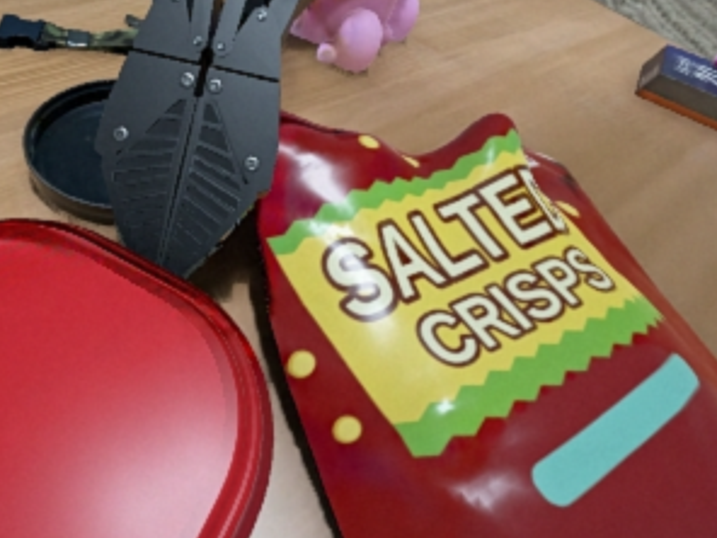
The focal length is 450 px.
The depth of the spot at pixel (303, 151) is 18.4 cm.
The blue white box near (703, 86) sits 41.3 cm from the camera.
The straight-line distance between the red container near (250, 512) and the blue white box near (703, 86) is 44.2 cm.
The spot at pixel (85, 340) lies at a distance from the key fob near (122, 44) of about 23.9 cm.
From the camera's viewpoint, the closer of the red container near (250, 512) and the spot at pixel (185, 190) is the red container near (250, 512).
